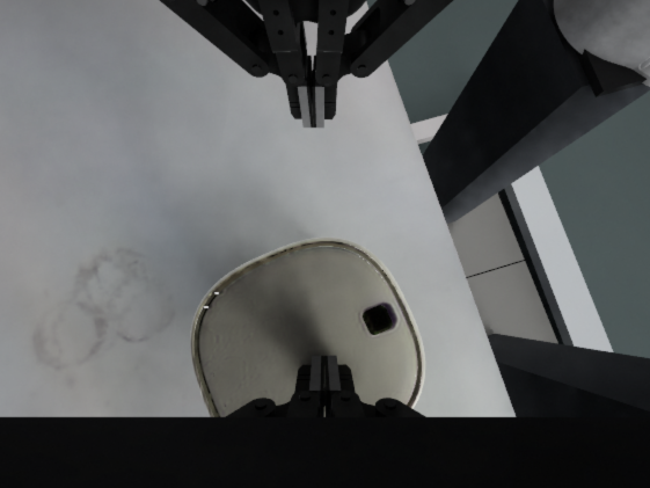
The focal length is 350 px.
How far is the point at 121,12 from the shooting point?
399 mm

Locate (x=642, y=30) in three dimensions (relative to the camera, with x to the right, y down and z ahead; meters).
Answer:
(0.297, -0.199, 0.338)

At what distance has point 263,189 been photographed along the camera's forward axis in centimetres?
36.0

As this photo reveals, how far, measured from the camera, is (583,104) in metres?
0.432

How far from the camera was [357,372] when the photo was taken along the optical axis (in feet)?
0.648

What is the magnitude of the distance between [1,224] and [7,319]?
9.7cm

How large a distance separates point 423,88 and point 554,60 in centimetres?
92.3

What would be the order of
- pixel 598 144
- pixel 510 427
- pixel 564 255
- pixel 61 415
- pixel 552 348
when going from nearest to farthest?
pixel 510 427
pixel 61 415
pixel 552 348
pixel 564 255
pixel 598 144

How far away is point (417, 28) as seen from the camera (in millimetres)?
158

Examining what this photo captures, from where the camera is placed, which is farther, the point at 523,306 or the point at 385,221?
the point at 523,306

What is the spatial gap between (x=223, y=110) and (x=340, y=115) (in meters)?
0.124

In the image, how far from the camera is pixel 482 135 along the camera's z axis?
1.918 ft

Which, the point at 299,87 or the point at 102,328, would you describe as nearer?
the point at 299,87

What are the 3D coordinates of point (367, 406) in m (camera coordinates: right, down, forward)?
(0.019, 0.071, 0.152)

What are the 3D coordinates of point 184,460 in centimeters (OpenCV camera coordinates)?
(-1.2, 1.8, 2.9)

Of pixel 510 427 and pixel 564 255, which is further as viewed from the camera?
pixel 564 255

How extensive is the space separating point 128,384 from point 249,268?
213mm

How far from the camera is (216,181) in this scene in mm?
362

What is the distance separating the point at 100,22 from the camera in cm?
39.7

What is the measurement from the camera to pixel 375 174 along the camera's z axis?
0.362m

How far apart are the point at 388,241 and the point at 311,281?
0.161 meters

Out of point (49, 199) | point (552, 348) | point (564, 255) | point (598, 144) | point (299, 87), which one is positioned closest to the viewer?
point (299, 87)

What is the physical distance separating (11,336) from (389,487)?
0.444 metres
